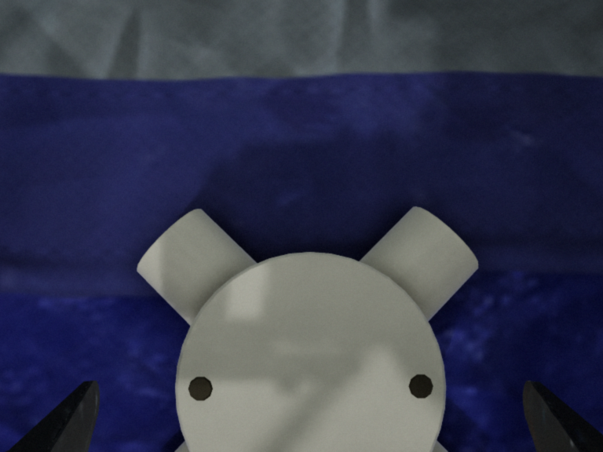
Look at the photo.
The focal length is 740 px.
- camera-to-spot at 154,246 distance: 19.5 cm
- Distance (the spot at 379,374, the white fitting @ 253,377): 3.1 cm
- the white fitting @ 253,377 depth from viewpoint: 18.1 cm
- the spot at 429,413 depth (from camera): 18.1 cm
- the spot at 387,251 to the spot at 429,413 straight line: 4.3 cm
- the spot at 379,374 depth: 18.2 cm
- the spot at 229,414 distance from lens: 18.0 cm
